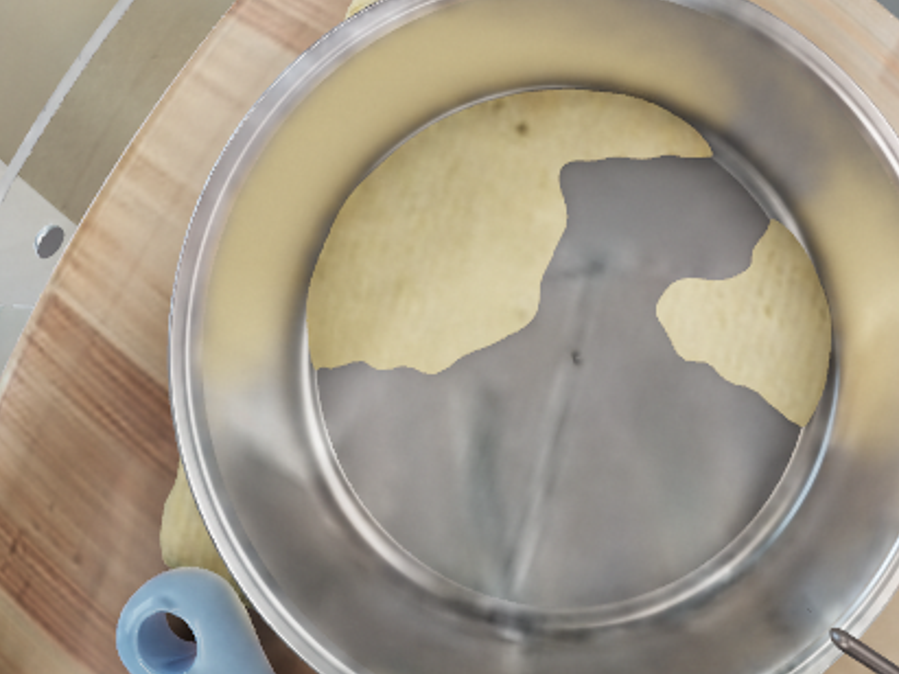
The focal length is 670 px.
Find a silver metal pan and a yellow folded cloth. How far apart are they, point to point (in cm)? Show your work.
Silver metal pan: at (407, 545), depth ≈ 10.0 cm
Yellow folded cloth: at (462, 217), depth ≈ 9.6 cm
Difference across the image ≈ 5.0 cm
Depth difference = 10.0 − 9.6 = 0.4 cm
Distance = √(difference across the image² + depth difference²) = √(5.0² + 0.4²) = 5.0 cm
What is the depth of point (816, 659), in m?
0.073
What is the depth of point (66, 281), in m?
0.103
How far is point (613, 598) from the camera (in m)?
0.100
